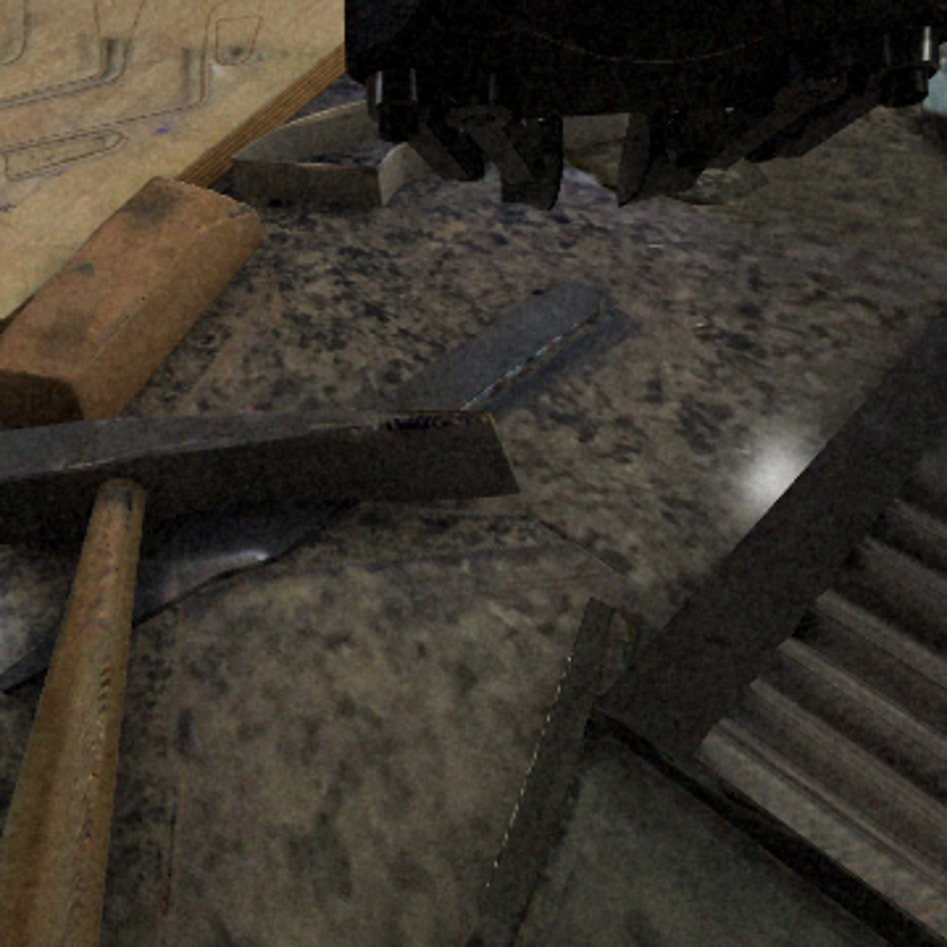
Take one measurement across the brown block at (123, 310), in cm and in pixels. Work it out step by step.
Real span ~ 5.3 cm
Opposite edges: (67, 260), (170, 353)
Span in pixels = sqrt((170 - 67)**2 + (353 - 260)**2) = 139 px
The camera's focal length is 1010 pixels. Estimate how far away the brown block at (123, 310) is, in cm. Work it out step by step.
Depth = focal length * real span / span in pixels = 1010 * 5.3 / 139 = 38.5 cm
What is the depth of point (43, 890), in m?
0.231
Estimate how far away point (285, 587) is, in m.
0.315
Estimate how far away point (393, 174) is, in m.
0.447
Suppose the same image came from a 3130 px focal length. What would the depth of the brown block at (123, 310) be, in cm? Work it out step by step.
Depth = focal length * real span / span in pixels = 3130 * 5.3 / 139 = 119.3 cm
